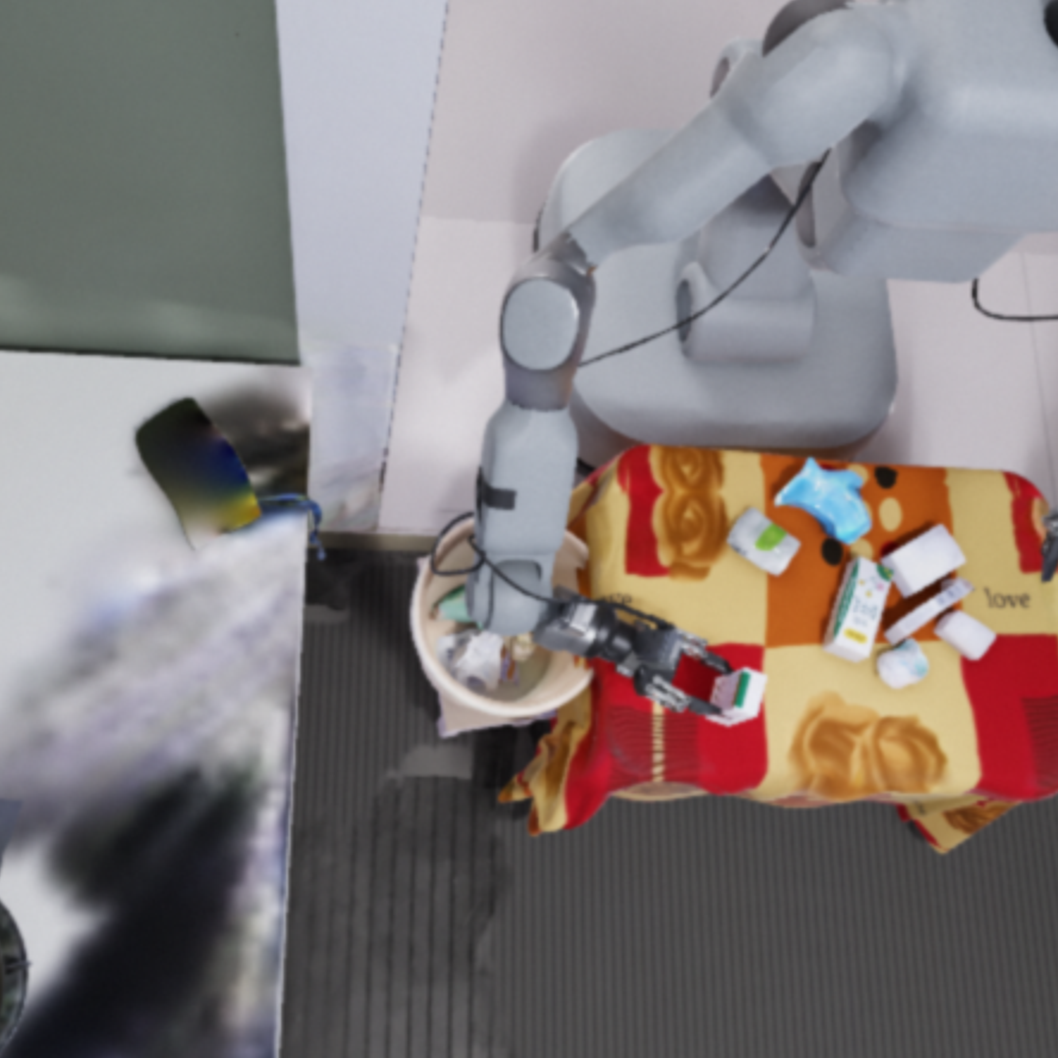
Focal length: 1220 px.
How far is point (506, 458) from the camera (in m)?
1.316
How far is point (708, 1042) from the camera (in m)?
1.920
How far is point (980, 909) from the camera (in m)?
2.020
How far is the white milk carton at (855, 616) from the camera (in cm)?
157.7
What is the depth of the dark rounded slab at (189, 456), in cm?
133.2
